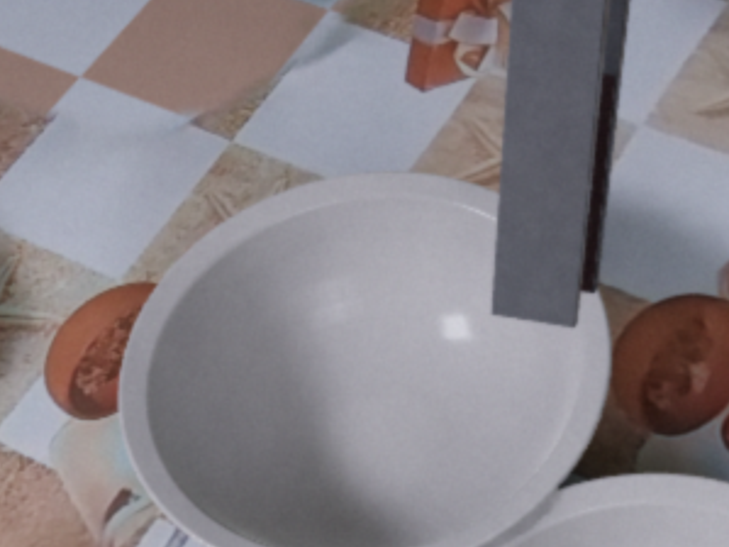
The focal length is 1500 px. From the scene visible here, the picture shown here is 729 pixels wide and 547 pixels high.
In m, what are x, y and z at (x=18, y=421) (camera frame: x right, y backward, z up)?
(-0.108, -0.484, -0.047)

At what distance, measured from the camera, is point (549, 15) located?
32.8 cm

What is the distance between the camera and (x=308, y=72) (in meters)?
0.56

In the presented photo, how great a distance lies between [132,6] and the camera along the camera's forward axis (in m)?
0.59

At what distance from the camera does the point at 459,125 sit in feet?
1.75

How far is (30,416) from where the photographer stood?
0.48m

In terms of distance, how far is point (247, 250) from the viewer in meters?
0.46

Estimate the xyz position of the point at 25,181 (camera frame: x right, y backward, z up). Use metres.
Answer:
(-0.117, -0.546, 0.031)

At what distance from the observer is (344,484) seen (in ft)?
1.47

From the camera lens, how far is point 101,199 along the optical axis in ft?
1.76

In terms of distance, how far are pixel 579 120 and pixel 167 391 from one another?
0.16 metres

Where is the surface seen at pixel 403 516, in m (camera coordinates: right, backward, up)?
(0.011, -0.435, -0.070)

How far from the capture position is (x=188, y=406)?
444 millimetres
